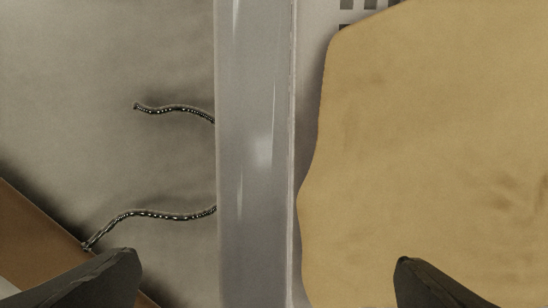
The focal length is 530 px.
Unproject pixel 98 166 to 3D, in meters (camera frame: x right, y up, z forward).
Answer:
(-0.073, -0.005, 0.220)

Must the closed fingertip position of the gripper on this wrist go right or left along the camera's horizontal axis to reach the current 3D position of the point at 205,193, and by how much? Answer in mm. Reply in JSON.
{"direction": "left", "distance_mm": 28}

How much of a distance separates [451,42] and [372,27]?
1.42 inches

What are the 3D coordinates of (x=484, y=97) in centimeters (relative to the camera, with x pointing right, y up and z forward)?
(9.3, 2.5, 23.4)

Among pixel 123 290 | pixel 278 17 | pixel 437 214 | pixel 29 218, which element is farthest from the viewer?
pixel 437 214

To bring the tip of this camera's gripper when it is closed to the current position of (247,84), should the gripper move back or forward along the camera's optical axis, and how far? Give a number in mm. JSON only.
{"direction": "back", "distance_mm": 28}

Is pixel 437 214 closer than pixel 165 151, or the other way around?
pixel 165 151

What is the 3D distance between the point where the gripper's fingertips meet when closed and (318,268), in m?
0.095

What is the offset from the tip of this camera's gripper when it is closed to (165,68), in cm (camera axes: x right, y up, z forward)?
(-4.1, 6.0, 7.2)

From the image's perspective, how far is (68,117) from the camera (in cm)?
21.2

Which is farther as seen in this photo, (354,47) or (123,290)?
(354,47)

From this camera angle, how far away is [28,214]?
8.01 inches

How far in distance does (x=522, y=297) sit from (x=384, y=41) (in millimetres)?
147

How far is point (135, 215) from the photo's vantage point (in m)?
0.212

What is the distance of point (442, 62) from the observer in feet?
0.742

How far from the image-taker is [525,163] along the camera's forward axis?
0.248 meters

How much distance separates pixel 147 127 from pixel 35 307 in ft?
0.422

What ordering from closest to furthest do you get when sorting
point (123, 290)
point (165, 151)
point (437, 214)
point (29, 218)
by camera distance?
1. point (123, 290)
2. point (29, 218)
3. point (165, 151)
4. point (437, 214)

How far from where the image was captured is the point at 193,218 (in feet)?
0.698

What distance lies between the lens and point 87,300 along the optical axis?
11.5cm

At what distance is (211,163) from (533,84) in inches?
5.85

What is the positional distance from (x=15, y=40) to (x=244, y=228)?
5.22 inches

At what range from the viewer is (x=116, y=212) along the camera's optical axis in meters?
0.228

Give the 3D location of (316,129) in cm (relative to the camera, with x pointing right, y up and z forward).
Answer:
(1.9, 1.1, 23.2)

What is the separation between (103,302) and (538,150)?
0.207m

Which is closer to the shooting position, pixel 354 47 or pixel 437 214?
pixel 354 47

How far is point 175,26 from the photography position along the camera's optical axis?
21.1cm
